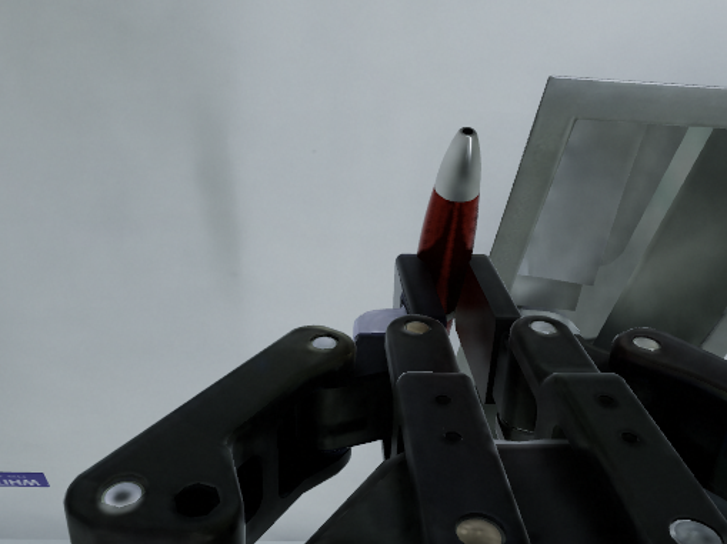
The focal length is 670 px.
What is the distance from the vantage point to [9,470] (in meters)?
0.48

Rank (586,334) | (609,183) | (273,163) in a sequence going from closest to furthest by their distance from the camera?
1. (273,163)
2. (609,183)
3. (586,334)

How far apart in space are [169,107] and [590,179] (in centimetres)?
34.5

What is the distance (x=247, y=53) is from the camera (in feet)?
0.85

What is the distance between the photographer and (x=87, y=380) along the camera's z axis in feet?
1.34

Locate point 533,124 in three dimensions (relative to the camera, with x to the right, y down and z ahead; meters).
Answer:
(0.072, -0.062, 0.287)

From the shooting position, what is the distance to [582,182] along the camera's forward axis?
0.51 metres

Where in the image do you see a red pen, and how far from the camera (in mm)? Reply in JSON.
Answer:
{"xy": [453, 206], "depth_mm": 151}

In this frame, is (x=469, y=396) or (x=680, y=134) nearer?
(x=469, y=396)

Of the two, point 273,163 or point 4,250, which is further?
point 4,250

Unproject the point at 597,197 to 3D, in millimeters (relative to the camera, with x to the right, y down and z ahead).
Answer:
(179, -57, 518)

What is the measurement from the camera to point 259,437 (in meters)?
0.11

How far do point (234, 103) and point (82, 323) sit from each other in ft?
0.56

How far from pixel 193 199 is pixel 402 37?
12.0cm

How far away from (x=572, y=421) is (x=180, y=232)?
25.6 centimetres

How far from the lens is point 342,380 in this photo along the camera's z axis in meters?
0.12

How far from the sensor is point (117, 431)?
451mm

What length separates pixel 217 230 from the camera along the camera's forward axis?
0.32 meters
